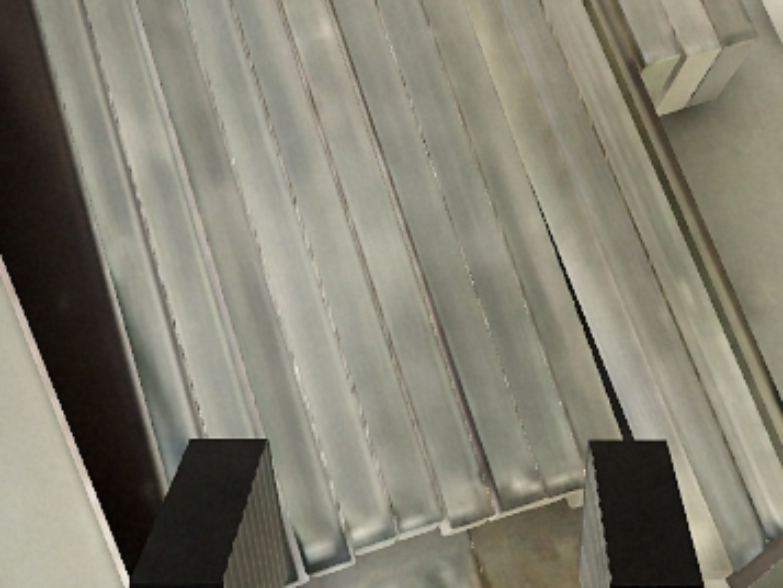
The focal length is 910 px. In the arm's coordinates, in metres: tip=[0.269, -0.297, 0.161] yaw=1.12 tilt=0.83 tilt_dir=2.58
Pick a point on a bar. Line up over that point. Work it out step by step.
Bar: at (566, 380)
Where the gripper would land: (402, 552)
Offset right in the picture ~ 0.034 m
Offset up in the picture ~ 0.035 m
Picture right, in the arm's axes = (cos(yaw), sin(yaw)) = (cos(1.12), sin(1.12)) = (0.436, 0.900)
Picture up, in the arm's axes = (-sin(yaw), cos(yaw)) = (-0.900, 0.436)
Move = offset right * picture right + offset up * picture up = 0.034 * (0.436, 0.900) + 0.035 * (-0.900, 0.436) = (-0.017, 0.046) m
Goal = tip + move = (0.269, -0.297) + (-0.017, 0.046) = (0.252, -0.251) m
Length of the move = sqrt((-0.017)**2 + 0.046**2) = 0.049 m
Lined up before the move (within 0.02 m)? 0.049 >= 0.02, so no
